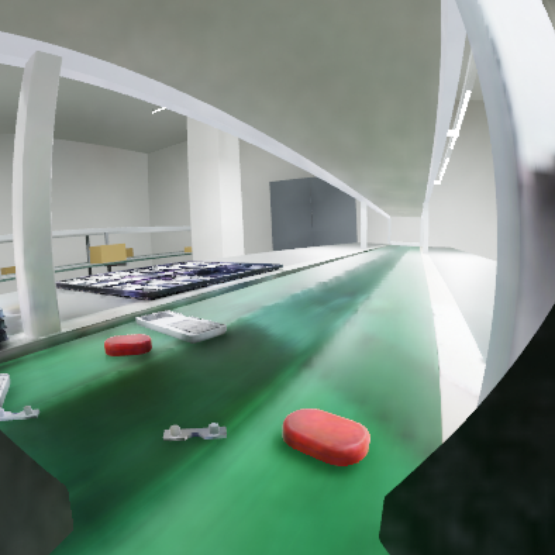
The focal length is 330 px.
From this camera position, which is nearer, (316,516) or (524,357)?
(524,357)

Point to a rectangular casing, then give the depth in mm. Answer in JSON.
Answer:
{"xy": [171, 331], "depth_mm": 383}

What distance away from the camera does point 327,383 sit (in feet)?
0.875

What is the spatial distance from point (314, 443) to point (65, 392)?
0.213 meters

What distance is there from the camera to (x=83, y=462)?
14.4cm

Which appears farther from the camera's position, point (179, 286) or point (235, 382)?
point (179, 286)

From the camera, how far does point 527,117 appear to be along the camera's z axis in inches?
4.07

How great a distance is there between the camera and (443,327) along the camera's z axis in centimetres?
42.3

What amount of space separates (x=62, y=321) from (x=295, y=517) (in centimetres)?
42.4

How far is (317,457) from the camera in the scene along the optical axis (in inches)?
6.44

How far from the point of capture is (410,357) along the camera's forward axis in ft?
1.056

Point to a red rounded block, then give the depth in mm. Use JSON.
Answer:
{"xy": [327, 444], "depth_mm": 161}

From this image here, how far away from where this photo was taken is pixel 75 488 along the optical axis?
0.399 feet

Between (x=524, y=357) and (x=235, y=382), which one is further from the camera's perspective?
(x=235, y=382)

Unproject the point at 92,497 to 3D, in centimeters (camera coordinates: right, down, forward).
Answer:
(-9.2, 11.1, 11.8)

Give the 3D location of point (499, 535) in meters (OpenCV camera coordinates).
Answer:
(0.028, 0.030, 0.024)

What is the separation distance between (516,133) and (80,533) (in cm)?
26.2

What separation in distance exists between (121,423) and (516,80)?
304 mm

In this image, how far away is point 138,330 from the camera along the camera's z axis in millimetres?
418
